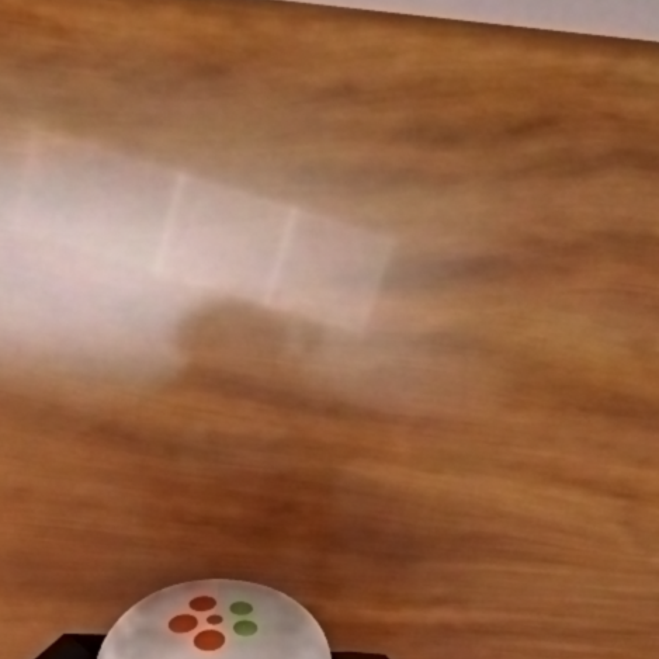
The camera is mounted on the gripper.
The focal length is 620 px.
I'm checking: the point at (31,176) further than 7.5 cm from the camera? Yes.
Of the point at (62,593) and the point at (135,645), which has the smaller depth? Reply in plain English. That's the point at (135,645).
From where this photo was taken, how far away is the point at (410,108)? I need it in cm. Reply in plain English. The camera is 11.2 cm from the point at (410,108).
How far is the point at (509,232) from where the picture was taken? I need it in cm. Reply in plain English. 11.8 cm from the camera.
